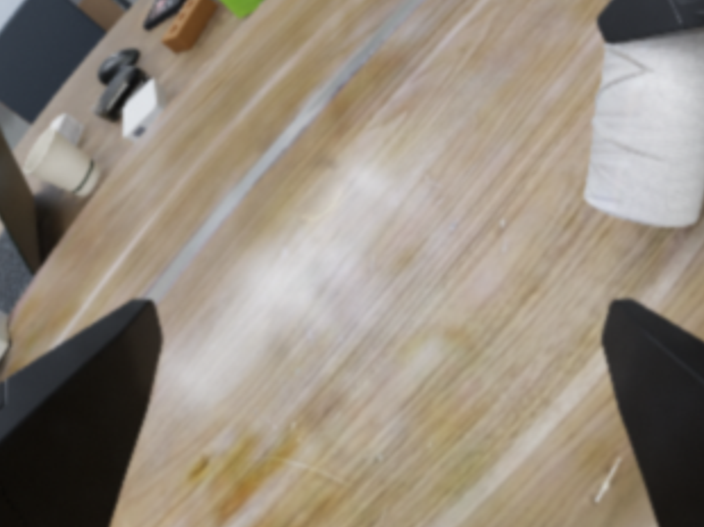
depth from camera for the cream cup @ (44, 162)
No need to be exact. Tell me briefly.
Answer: The cream cup @ (44, 162) sits 77 cm from the camera.
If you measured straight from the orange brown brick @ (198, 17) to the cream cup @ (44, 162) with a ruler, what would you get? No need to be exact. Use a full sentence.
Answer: In the real scene, the orange brown brick @ (198, 17) and the cream cup @ (44, 162) are separated by 35 cm, point to point.
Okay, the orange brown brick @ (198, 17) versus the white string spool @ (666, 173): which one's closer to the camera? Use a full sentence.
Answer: Between the orange brown brick @ (198, 17) and the white string spool @ (666, 173), the one more in the foreground is the white string spool.
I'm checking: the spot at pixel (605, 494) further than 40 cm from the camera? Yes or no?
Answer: no
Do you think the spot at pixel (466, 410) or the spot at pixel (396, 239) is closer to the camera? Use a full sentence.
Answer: From the camera's viewpoint, the closer of the spot at pixel (466, 410) and the spot at pixel (396, 239) is the spot at pixel (466, 410).
